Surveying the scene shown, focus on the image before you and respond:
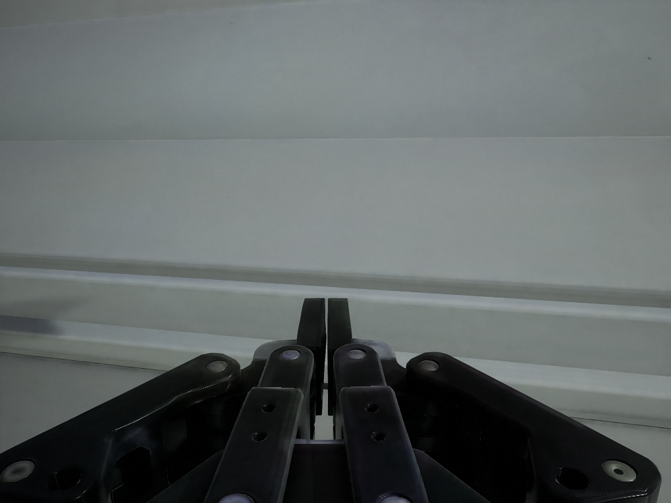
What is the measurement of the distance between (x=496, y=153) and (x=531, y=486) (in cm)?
18.6

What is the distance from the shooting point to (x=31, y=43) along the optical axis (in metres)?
0.429

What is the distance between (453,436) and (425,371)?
2.4cm

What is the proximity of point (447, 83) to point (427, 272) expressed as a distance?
0.135 metres

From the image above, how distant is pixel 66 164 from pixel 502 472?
0.952ft

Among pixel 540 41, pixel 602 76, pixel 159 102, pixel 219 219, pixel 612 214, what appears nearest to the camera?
pixel 612 214

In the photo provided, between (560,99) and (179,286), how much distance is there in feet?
0.720

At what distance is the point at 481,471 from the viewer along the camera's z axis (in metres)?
0.126

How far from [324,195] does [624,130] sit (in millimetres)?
151

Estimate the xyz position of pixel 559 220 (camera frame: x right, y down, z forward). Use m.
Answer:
(0.095, -0.013, 0.235)

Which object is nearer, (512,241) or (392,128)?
(512,241)

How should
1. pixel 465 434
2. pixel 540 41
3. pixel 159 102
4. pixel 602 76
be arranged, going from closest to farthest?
1. pixel 465 434
2. pixel 602 76
3. pixel 540 41
4. pixel 159 102

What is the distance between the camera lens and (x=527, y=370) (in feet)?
0.895

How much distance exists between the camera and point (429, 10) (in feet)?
1.157

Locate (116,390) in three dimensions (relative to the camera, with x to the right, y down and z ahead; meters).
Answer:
(-0.141, 0.090, 0.357)

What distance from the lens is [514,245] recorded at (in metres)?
0.233

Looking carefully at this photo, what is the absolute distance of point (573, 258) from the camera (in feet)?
0.735

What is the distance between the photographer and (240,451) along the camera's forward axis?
10.0 cm

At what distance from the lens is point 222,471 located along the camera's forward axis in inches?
3.76

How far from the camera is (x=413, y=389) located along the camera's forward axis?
13.8 cm

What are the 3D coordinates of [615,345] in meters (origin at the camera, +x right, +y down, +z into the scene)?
(0.123, 0.041, 0.242)

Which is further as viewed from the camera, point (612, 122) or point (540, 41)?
point (540, 41)

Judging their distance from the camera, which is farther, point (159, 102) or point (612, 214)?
point (159, 102)
